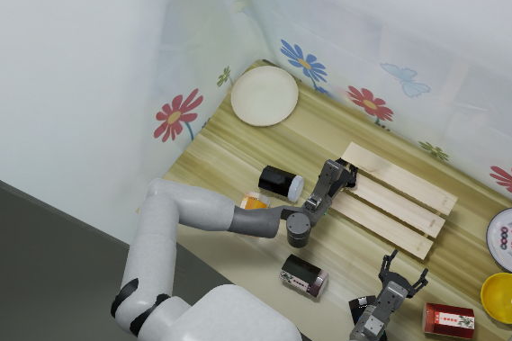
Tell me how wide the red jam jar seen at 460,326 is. Around 0.09 m
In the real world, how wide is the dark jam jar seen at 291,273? Around 0.09 m
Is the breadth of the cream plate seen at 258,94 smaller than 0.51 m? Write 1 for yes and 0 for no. 1
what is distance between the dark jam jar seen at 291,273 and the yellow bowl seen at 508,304 Around 0.55 m
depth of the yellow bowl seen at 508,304 Around 1.24 m
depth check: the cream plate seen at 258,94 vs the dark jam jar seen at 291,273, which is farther The cream plate
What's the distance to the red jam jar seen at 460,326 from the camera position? Around 1.18 m
